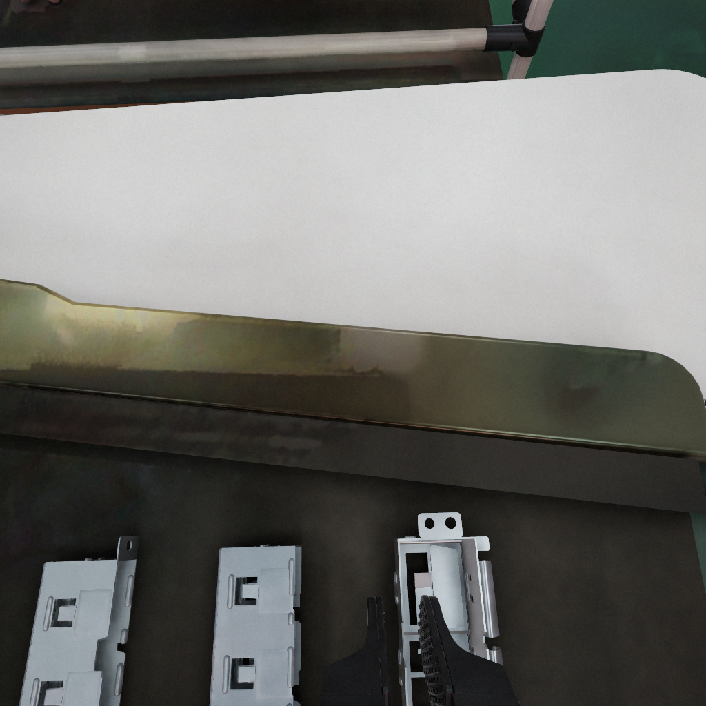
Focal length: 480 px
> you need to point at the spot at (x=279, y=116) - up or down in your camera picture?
up
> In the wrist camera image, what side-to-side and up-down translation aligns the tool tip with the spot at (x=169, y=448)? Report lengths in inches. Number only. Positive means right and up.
(-3.5, 1.5)
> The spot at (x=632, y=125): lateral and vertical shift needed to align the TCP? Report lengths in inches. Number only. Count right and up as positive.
(6.5, 7.9)
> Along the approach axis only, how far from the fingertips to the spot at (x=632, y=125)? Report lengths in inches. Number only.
7.6
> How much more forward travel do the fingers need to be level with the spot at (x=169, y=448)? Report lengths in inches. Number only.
1.9
